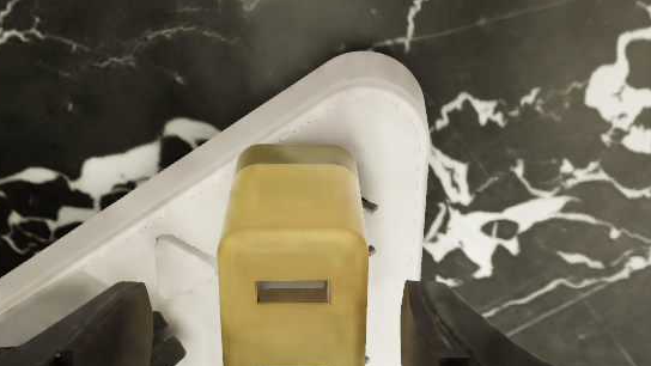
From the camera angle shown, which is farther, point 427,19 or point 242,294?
point 427,19

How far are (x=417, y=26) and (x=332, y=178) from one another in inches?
2.31

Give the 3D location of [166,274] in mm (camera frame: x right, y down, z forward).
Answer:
(-37, 21, 186)

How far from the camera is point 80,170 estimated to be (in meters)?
0.232

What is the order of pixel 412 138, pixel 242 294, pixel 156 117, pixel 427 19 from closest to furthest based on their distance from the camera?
pixel 242 294
pixel 412 138
pixel 427 19
pixel 156 117

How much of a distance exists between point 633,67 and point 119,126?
0.135m

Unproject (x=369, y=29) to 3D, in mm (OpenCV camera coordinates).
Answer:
(11, -38, 199)

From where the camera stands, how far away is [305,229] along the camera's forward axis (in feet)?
0.447

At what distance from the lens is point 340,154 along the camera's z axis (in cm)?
16.9

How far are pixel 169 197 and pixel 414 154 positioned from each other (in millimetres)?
57

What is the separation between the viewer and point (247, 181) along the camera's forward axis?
0.155 meters

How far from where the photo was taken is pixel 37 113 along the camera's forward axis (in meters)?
0.227

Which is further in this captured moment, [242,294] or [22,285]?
[22,285]

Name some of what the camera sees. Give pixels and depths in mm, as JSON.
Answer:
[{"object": "yellow plug", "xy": [311, 245], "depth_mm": 135}]

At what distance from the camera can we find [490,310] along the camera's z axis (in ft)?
0.730

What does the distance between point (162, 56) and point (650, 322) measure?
149 mm

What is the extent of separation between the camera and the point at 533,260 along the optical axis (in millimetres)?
214

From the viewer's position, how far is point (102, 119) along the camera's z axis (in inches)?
8.81
